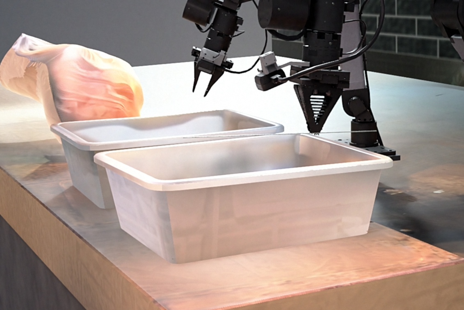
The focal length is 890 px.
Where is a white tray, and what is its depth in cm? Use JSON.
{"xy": [272, 172], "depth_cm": 131.9}
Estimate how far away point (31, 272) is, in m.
2.120
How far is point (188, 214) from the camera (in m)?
1.296
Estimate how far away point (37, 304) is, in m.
2.092
